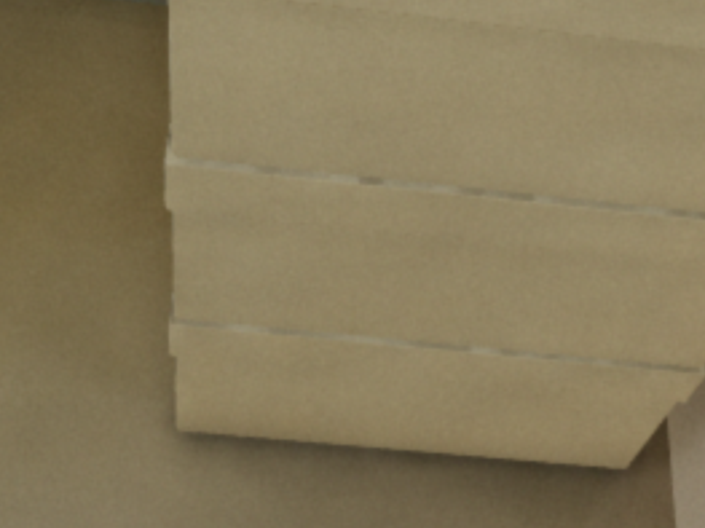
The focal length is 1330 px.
Compute the depth of the surface at 625,196 in camera coordinates. Use metres.
Answer:
Roughly 0.417m from the viewpoint.
Compute the depth of the surface at 443,523 in camera coordinates. Use metres.
Answer:
Roughly 0.590m from the viewpoint.
Compute the depth of the surface at 666,229 in camera coordinates. Use metres.
Answer:
Roughly 0.428m from the viewpoint.
Compute the depth of the surface at 561,406 in camera coordinates. Use metres.
Answer:
Roughly 0.555m from the viewpoint.
